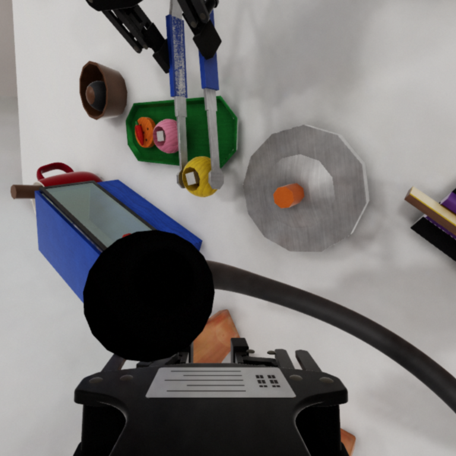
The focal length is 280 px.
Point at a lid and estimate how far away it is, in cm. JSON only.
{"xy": [290, 195], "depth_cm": 20.9}
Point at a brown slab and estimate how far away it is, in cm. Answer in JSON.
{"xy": [429, 209], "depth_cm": 12.6}
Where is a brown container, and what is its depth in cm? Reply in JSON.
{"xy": [114, 90], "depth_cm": 34.7}
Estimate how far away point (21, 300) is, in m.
0.481
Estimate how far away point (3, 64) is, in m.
1.090
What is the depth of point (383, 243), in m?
0.220
